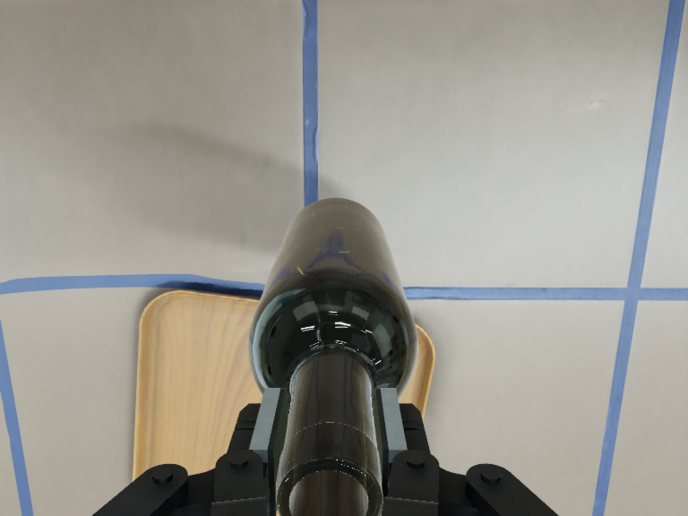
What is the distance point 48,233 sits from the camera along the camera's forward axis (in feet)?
1.48

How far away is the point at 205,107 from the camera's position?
0.42m

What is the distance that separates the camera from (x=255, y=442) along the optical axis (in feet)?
0.56

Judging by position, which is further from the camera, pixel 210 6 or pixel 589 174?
pixel 589 174

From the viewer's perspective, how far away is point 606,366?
0.48 m

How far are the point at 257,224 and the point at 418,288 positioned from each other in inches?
5.01

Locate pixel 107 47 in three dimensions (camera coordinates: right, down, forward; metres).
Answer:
(-0.157, -0.140, 0.413)

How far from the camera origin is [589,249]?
1.488 feet

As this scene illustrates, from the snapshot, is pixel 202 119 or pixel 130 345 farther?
pixel 130 345

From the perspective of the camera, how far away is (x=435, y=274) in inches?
18.07

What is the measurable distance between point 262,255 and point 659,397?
32.9 centimetres

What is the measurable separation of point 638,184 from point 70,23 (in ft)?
1.32

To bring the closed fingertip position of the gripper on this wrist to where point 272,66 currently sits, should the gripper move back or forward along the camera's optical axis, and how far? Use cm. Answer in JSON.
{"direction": "forward", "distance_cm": 21.7}

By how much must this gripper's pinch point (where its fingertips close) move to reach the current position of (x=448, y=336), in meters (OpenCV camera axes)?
(0.084, 0.007, 0.274)

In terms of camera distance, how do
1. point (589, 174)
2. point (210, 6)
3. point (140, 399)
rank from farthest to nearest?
point (140, 399) → point (589, 174) → point (210, 6)

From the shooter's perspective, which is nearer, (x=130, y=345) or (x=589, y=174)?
(x=589, y=174)

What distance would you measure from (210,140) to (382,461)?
1.027 feet

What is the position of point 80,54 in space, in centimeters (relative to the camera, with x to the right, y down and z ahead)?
(-17.5, -13.5, 41.4)

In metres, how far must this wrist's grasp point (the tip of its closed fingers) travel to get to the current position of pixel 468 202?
0.28

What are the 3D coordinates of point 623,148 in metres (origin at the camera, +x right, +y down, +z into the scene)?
(0.194, -0.076, 0.432)

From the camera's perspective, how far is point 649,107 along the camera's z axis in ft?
1.39

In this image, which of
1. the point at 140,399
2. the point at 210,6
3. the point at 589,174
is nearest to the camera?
the point at 210,6

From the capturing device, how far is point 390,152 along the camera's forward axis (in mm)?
433

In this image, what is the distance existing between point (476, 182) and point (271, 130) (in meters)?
0.15

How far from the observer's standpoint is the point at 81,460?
0.51 m

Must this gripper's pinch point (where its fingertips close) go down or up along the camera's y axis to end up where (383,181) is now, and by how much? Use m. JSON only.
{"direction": "up", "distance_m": 0.107}
